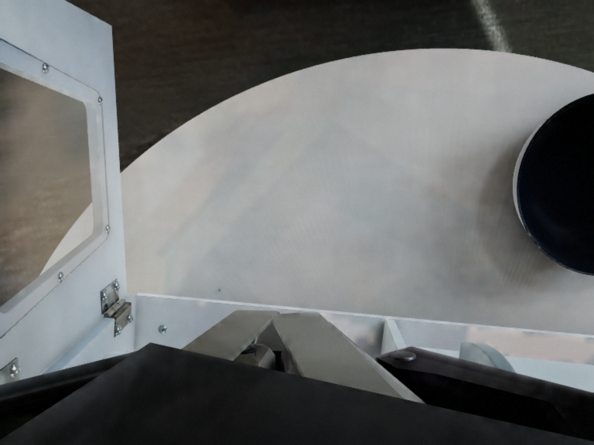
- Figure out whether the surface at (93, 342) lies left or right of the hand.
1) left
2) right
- 1
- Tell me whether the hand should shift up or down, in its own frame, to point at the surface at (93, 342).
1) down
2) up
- 1
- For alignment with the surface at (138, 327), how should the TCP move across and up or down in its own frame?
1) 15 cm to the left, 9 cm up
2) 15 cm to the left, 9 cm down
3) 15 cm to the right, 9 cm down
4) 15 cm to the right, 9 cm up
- 2
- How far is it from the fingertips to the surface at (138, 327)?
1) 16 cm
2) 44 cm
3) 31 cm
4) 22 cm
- 2
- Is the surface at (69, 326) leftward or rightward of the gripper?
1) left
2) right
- 1
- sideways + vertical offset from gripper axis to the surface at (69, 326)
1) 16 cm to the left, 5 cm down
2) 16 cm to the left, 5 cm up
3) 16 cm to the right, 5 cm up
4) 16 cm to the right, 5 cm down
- 1
